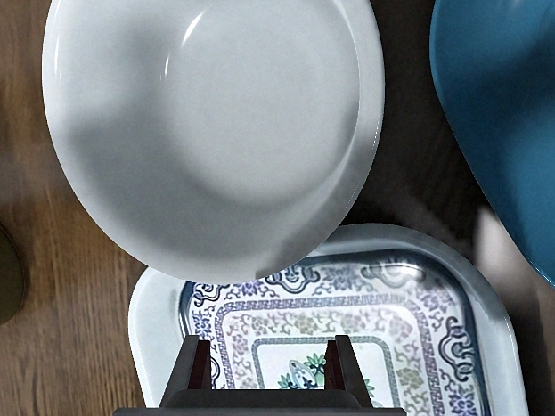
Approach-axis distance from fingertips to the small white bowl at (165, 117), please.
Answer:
Still 9.4 centimeters.
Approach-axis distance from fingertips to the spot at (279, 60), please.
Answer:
Still 8.0 centimeters.
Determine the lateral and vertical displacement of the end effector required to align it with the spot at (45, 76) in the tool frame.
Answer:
The gripper should go 7.5 centimeters left and 7.0 centimeters up.
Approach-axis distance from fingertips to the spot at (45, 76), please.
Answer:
Still 6.8 centimeters.
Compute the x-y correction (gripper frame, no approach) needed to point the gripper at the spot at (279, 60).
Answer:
Move 0.4 centimeters right and 7.5 centimeters up.
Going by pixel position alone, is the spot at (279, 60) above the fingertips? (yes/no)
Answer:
Yes.
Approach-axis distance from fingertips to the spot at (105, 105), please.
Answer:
Still 7.8 centimeters.
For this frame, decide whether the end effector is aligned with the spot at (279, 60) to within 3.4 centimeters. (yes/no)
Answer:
No
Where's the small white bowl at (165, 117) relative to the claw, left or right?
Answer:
That's left.
